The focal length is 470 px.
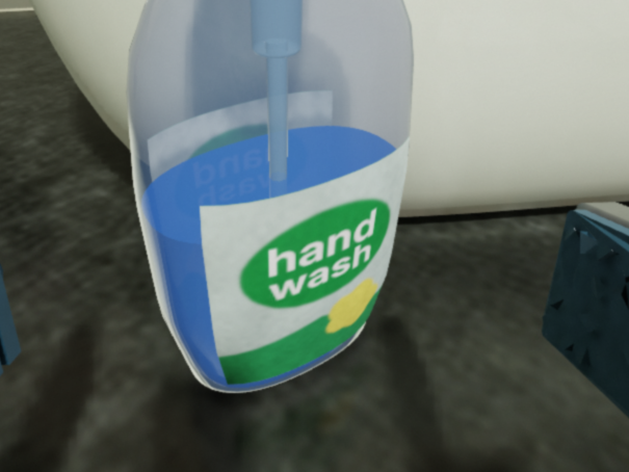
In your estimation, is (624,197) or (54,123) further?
(54,123)

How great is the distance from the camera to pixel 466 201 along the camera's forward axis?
18.6 centimetres

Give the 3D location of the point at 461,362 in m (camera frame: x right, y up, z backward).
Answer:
(0.045, -0.040, -0.150)

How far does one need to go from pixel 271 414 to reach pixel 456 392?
5.5 centimetres

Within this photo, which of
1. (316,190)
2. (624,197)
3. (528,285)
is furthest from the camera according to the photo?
(624,197)

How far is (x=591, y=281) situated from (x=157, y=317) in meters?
0.13

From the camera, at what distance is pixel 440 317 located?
0.539ft

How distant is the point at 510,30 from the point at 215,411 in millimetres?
130

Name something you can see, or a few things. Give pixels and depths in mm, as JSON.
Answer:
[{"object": "clear soap bottle", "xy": [220, 99], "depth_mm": 78}]

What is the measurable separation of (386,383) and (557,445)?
0.05 metres

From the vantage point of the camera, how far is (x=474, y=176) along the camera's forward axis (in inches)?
6.74

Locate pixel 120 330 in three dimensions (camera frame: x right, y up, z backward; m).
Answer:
(-0.066, -0.032, -0.153)

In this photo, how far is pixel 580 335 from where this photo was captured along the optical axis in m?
0.07

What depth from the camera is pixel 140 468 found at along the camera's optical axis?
4.64 inches

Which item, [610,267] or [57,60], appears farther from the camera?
[57,60]

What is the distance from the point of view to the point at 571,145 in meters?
0.17

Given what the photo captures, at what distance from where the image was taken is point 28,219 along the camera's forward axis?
7.71 inches

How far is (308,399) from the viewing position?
0.449 ft
